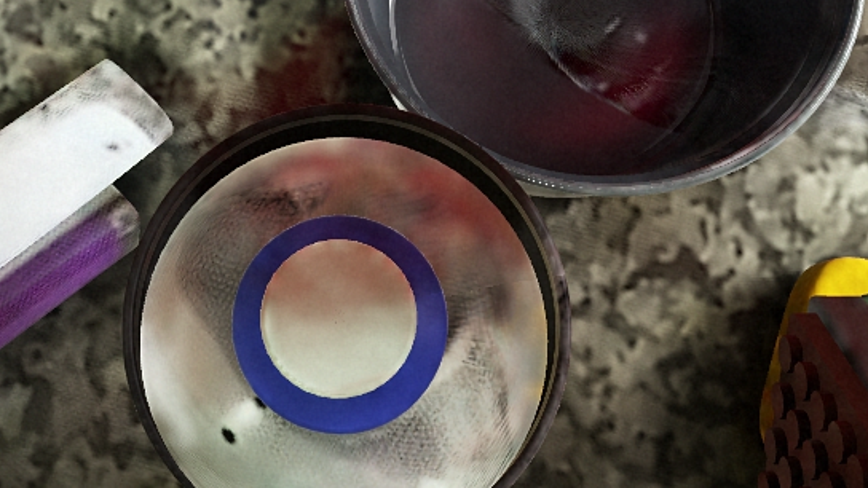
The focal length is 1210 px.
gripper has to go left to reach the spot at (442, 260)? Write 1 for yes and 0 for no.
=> 0
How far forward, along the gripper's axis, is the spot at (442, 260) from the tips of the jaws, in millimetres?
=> 39
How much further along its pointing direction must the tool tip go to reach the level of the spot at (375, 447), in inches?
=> 1.0
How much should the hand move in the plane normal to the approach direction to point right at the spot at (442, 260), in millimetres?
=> right 12, down 14
